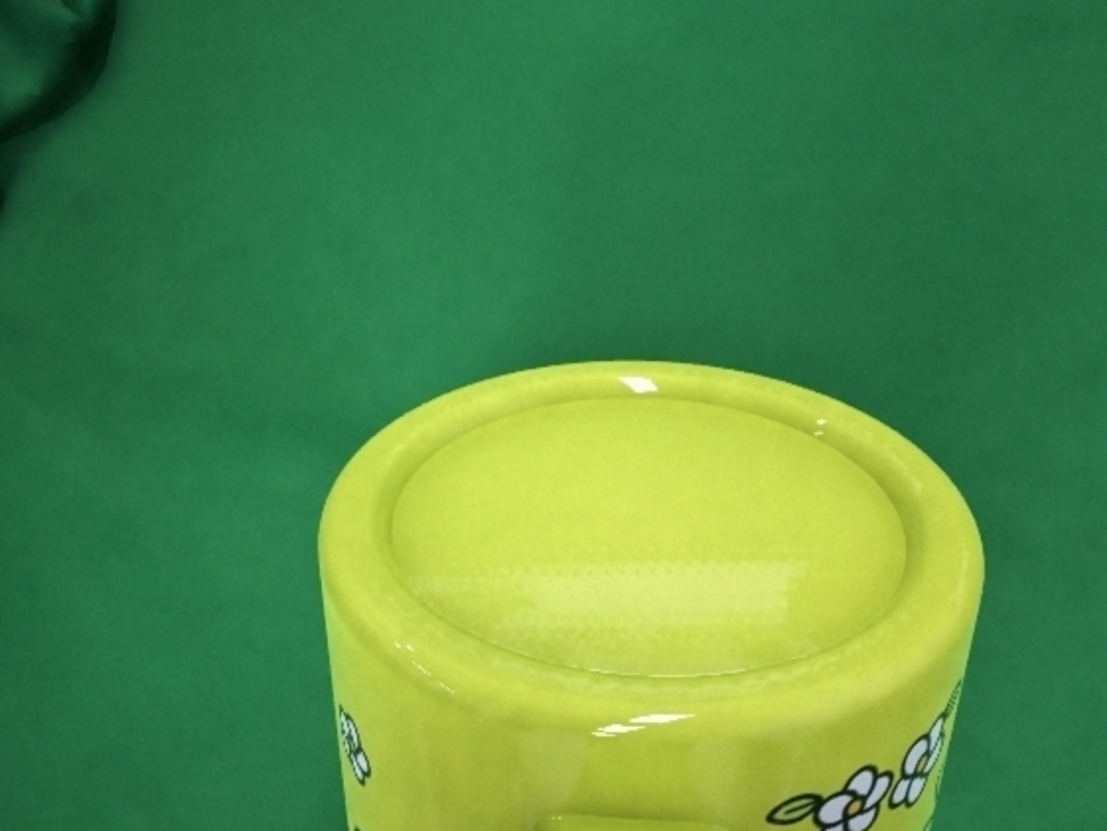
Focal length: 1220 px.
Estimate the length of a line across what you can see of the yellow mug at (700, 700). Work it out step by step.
True size ~ 7.2 cm
Edges: (333, 700), (959, 700)
Size in pixels = 959 - 333 = 626 px
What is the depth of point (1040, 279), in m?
0.258
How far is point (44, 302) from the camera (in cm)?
27.5
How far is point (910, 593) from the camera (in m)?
0.138
